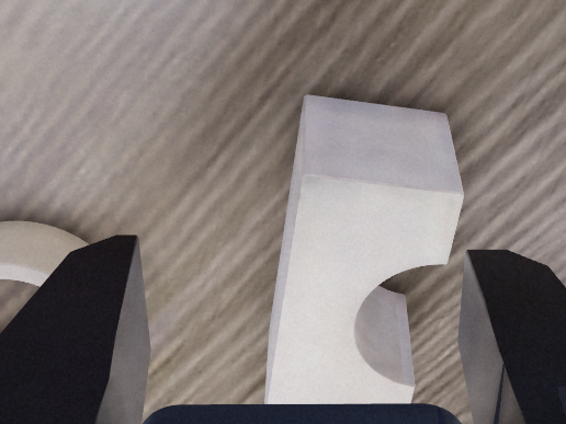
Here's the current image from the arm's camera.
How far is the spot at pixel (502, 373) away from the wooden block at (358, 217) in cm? 5.1
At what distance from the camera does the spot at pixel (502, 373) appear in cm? 13.3
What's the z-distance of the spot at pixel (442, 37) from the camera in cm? 18.9
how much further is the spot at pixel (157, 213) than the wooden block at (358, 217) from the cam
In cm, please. 3.7
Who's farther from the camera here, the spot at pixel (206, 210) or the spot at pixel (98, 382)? spot at pixel (206, 210)
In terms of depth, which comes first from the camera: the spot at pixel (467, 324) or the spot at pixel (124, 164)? spot at pixel (467, 324)
